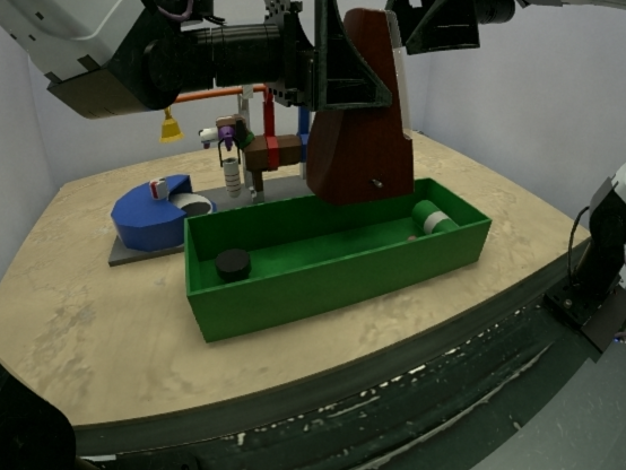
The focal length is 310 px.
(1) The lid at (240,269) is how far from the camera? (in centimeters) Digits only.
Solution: 33.1
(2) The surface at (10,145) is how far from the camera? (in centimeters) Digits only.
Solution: 42.6
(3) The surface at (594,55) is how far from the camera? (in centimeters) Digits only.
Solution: 36.9
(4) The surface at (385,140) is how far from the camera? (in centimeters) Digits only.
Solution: 28.8
